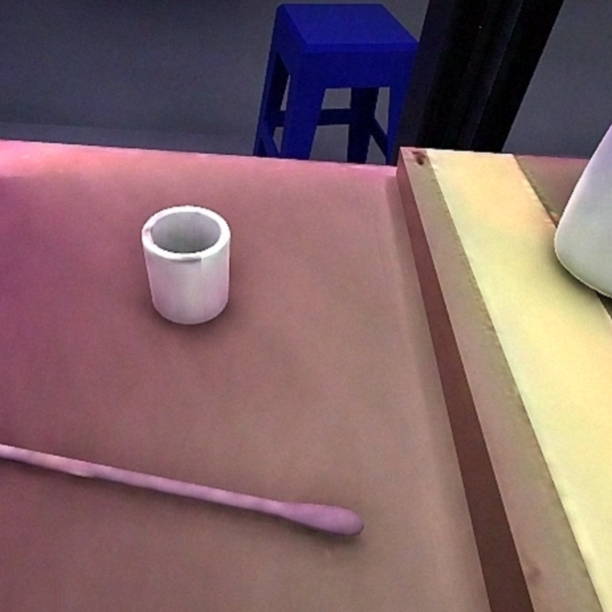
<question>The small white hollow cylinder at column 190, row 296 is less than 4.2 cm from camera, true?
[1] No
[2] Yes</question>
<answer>1</answer>
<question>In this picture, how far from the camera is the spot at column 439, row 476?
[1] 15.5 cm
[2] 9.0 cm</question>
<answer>2</answer>
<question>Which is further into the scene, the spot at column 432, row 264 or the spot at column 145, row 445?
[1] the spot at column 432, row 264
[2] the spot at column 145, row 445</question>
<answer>1</answer>
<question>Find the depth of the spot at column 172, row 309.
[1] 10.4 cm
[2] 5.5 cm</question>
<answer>1</answer>
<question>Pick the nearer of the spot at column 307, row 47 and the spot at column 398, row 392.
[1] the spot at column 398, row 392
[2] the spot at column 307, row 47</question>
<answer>1</answer>
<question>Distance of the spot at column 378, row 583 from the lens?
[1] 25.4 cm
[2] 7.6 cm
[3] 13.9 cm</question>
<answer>2</answer>
